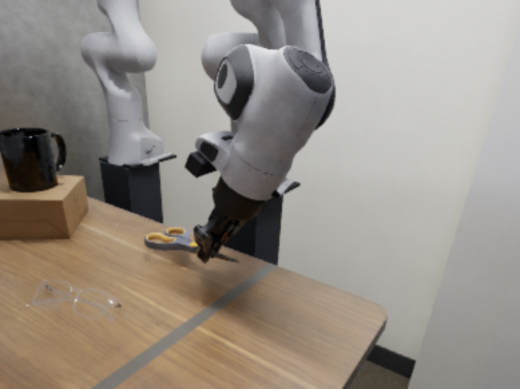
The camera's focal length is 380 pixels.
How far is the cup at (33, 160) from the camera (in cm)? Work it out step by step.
Actual size ≈ 12.9 cm
Opposite edges: (3, 160), (65, 160)
Size in the image = 65 - 3 = 62 px
Depth = focal length × actual size / size in the image = 380 × 12.9 / 62 = 79.1 cm
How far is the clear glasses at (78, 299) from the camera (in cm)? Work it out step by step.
Actual size ≈ 12.9 cm
Opposite edges: (36, 291), (119, 308)
Size in the image = √((119 - 36)² + (308 - 291)²) = 85 px
Depth = focal length × actual size / size in the image = 380 × 12.9 / 85 = 57.7 cm
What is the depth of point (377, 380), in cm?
158.8
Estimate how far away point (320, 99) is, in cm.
43.0
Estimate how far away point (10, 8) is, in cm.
132.4
